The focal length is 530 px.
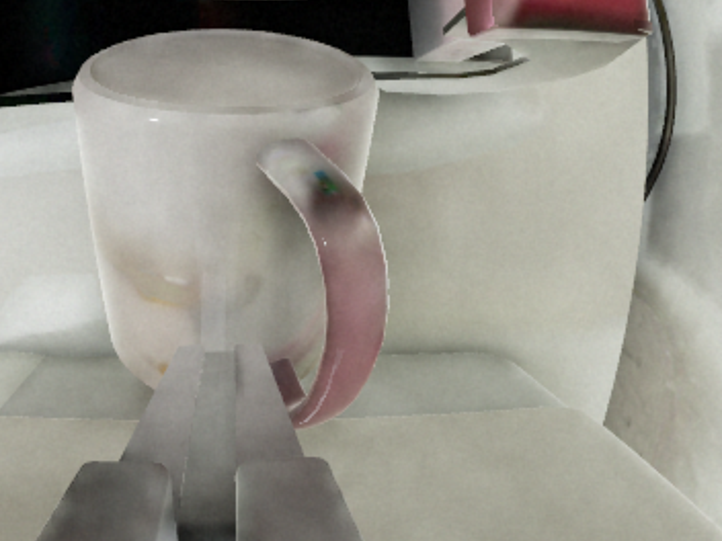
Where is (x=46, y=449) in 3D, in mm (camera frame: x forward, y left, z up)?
(130, 92, -53)

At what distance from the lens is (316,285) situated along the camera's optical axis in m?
0.145

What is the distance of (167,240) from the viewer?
117 millimetres

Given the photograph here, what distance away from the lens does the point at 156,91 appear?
4.39 inches

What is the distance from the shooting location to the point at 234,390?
0.065 meters

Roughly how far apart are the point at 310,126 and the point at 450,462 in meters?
0.103

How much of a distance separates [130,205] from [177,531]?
0.309 ft

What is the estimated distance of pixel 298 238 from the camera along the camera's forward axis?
12.7 centimetres

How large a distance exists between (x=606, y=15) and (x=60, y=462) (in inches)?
6.82

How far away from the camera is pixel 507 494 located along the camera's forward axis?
134mm

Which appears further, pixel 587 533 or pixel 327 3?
pixel 327 3

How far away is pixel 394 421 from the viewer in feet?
0.571

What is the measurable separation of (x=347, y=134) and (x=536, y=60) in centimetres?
6.2

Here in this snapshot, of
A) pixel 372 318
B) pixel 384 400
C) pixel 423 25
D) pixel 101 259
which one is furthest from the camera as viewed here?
pixel 384 400

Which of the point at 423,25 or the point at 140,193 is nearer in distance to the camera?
the point at 140,193

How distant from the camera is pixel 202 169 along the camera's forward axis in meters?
0.106

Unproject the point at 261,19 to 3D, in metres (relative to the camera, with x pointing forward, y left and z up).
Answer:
(0.166, 0.030, 0.087)
